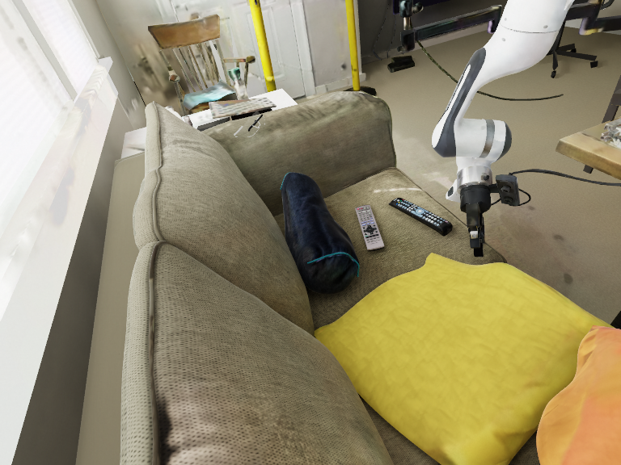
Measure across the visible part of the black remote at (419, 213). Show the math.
Actual size ≈ 20.6 cm
Endpoints: (394, 199), (450, 231)
Apparent size = √((450 - 394)² + (231 - 199)²) = 64 px
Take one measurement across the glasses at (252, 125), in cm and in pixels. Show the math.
Actual size ≈ 10.4 cm
Endpoints: (241, 137), (262, 115)
Apparent size = √((262 - 241)² + (137 - 115)²) = 30 px
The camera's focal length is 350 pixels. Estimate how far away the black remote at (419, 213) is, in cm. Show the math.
Depth = focal length · actual size / apparent size = 350 · 20.6 / 64 = 112.7 cm
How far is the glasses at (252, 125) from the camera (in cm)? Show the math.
Depth = focal length · actual size / apparent size = 350 · 10.4 / 30 = 121.3 cm
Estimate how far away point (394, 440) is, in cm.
63.8
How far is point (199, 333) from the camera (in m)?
0.398
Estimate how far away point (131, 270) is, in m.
0.689
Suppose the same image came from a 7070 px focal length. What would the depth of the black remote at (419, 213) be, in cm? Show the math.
Depth = focal length · actual size / apparent size = 7070 · 20.6 / 64 = 2275.7 cm
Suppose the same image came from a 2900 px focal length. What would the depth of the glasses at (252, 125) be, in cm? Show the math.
Depth = focal length · actual size / apparent size = 2900 · 10.4 / 30 = 1005.3 cm
